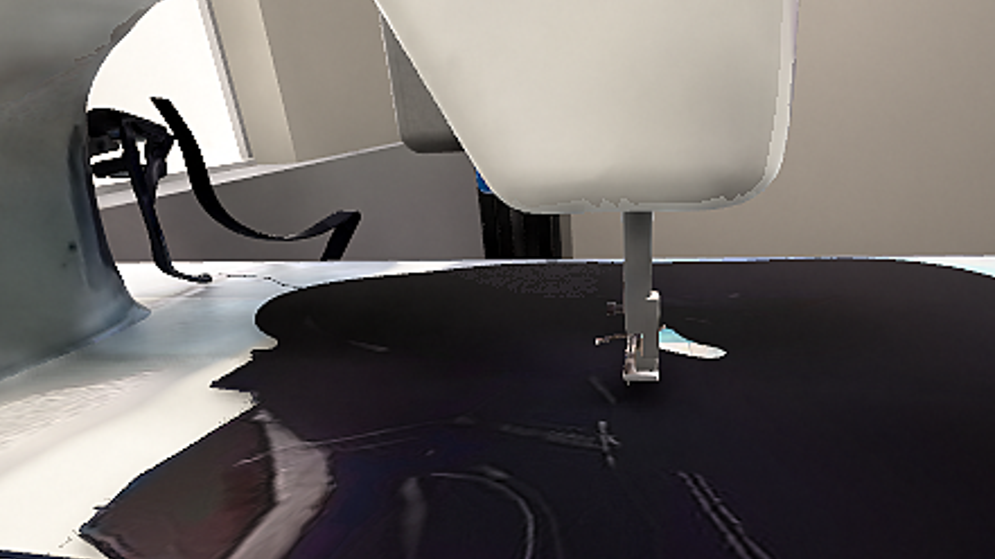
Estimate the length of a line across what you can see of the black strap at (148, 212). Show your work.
Real size: about 8.4 cm
Endpoints: (122, 110), (165, 274)
Size in the image = sqrt((165 - 122)^2 + (274 - 110)^2) = 170 px
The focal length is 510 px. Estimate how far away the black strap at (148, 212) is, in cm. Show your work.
Depth = focal length * real size / size in the image = 510 * 8.4 / 170 = 25.2 cm
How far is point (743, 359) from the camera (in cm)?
18.4
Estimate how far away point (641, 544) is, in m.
0.106
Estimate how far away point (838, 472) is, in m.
0.124
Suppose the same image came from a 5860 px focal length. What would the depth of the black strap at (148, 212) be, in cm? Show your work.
Depth = focal length * real size / size in the image = 5860 * 8.4 / 170 = 289.6 cm
